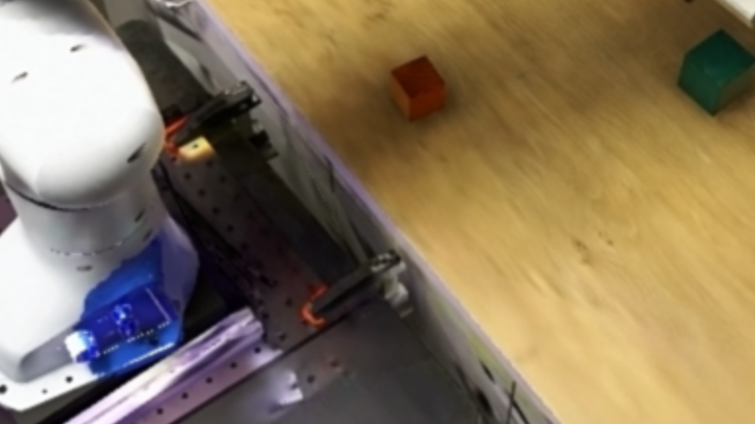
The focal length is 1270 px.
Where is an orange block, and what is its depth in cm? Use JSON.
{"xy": [420, 93], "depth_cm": 119.1}
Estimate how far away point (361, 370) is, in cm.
117.8
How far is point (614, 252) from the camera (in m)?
1.150
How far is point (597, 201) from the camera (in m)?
1.179
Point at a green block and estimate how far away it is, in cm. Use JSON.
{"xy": [718, 83], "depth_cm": 119.2}
